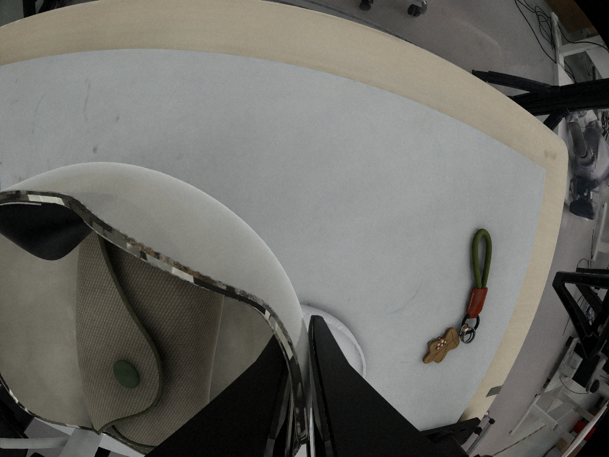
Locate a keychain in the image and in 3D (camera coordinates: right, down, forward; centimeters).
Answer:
[442,346], at (15.9, 13.5, 26.6)

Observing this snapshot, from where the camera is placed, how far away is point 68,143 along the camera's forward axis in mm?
172

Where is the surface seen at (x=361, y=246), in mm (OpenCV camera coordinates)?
(50, 16, 235)

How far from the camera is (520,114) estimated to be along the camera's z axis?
10.53 inches

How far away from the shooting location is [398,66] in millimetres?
231

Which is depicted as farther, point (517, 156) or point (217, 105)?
point (517, 156)

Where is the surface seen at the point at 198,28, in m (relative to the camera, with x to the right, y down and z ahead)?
(-0.098, -0.186, 0.192)

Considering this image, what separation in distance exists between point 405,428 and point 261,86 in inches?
8.84

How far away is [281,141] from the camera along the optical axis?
208 mm

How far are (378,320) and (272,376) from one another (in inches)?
8.65

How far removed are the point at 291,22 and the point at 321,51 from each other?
0.042m

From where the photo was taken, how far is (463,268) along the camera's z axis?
0.858ft

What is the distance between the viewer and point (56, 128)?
0.545 feet

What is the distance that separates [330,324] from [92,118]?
10.91 inches

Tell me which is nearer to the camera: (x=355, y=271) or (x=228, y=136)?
(x=228, y=136)

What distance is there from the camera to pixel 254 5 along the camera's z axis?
196 millimetres

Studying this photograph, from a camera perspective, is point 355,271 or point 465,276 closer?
point 355,271

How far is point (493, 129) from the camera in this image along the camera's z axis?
0.860 ft
